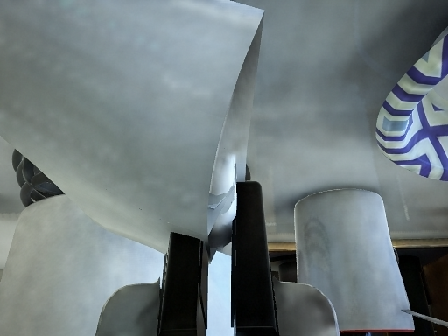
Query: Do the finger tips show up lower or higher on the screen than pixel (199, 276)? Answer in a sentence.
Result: In the picture, the finger tips appear higher than pixel (199, 276).
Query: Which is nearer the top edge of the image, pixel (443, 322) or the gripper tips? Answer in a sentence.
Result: The gripper tips are nearer the top of the image than pixel (443, 322).
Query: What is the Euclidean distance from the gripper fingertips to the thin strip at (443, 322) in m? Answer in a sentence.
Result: The gap from the gripper tips to the thin strip at (443, 322) is around 0.19 meters.
